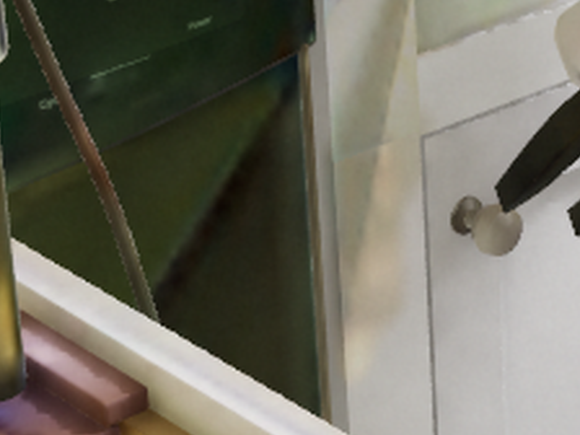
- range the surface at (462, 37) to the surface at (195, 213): 0.19 m
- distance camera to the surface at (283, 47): 1.31 m
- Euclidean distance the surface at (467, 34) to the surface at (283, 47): 0.13 m
